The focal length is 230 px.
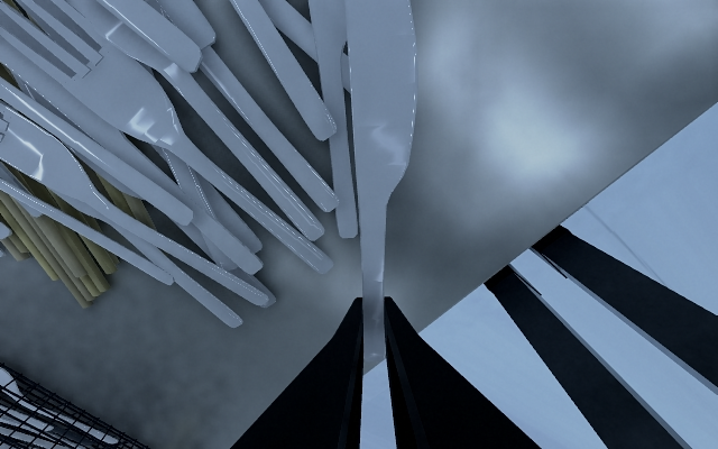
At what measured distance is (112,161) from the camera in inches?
3.96

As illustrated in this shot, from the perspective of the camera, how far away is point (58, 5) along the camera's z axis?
0.268ft

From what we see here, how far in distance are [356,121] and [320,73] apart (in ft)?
0.148

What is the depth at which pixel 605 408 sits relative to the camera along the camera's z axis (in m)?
0.216

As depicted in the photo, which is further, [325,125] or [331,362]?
[325,125]

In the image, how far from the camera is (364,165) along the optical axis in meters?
0.076

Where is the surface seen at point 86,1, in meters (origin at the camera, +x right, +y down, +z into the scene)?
(-0.098, -0.081, 0.084)

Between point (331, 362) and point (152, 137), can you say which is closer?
point (331, 362)

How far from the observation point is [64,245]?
0.131 metres

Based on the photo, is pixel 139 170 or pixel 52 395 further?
pixel 52 395

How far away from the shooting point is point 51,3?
0.086m

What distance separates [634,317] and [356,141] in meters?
0.345

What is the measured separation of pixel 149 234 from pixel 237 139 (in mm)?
66

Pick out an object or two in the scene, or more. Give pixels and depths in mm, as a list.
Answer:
- tan chopstick [27, 240]: 133 mm
- white knife [380, 79]: 66 mm
- white fork [67, 220]: 112 mm

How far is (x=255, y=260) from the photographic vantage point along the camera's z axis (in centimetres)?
13.1

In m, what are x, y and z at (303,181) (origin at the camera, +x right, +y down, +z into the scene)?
(-0.028, -0.022, 0.116)

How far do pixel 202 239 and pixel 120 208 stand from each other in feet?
0.125

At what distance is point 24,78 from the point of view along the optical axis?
89mm
